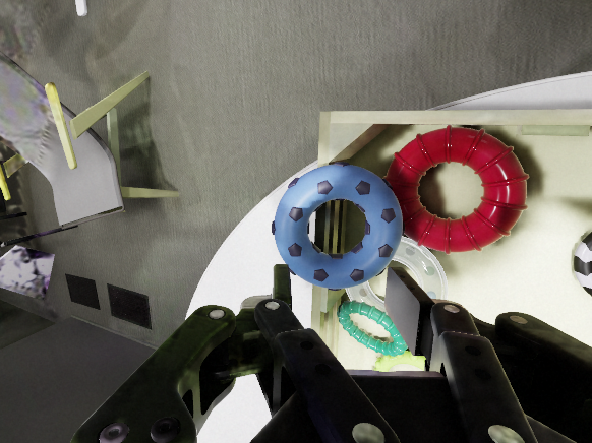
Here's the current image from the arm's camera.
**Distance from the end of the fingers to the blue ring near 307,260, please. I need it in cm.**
roughly 9 centimetres

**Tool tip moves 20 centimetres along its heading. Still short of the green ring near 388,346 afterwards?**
no

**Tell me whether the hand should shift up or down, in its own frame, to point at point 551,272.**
In the end effector's frame, pointing straight at point 551,272 requires the gripper to move down.

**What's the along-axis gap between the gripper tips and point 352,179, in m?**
Roughly 0.09 metres.

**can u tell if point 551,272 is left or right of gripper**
Easy: right.

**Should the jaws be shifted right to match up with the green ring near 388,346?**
yes

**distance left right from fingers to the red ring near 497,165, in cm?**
Around 12 centimetres right.

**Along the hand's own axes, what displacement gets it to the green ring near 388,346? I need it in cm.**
Move the gripper 7 centimetres right, 11 centimetres down and 11 centimetres forward.

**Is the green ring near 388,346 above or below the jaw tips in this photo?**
The green ring near 388,346 appears below the jaw tips in the photo.

